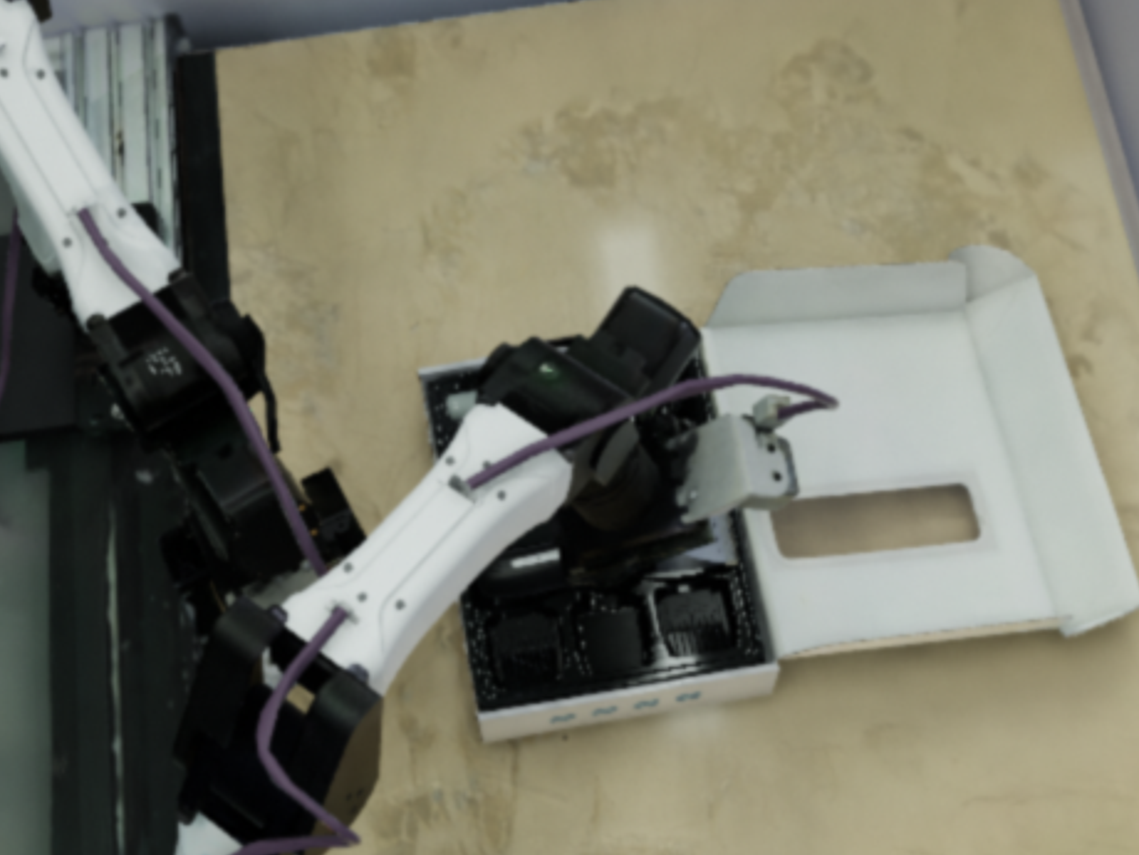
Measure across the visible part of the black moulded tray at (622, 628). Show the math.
Physical span: about 20.1 cm
Opposite edges: (465, 640), (749, 587)
Span in the image = sqrt((749 - 465)^2 + (640 - 587)^2) = 289 px
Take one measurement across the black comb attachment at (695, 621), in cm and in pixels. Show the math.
Physical span: about 4.6 cm
Opposite edges: (661, 627), (727, 616)
Span in the image = sqrt((727 - 661)^2 + (627 - 616)^2) = 67 px
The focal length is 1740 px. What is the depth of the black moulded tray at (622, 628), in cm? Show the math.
Distance = focal length * physical span / span in the image = 1740 * 20.1 / 289 = 121.0 cm
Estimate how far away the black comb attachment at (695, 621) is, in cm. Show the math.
Distance = focal length * physical span / span in the image = 1740 * 4.6 / 67 = 119.5 cm
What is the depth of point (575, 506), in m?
1.084
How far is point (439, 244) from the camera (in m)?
1.393
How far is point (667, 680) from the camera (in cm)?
118.8
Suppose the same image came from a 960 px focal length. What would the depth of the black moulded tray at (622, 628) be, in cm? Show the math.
Distance = focal length * physical span / span in the image = 960 * 20.1 / 289 = 66.8 cm
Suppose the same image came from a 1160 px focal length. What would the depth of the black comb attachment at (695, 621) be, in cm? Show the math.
Distance = focal length * physical span / span in the image = 1160 * 4.6 / 67 = 79.6 cm
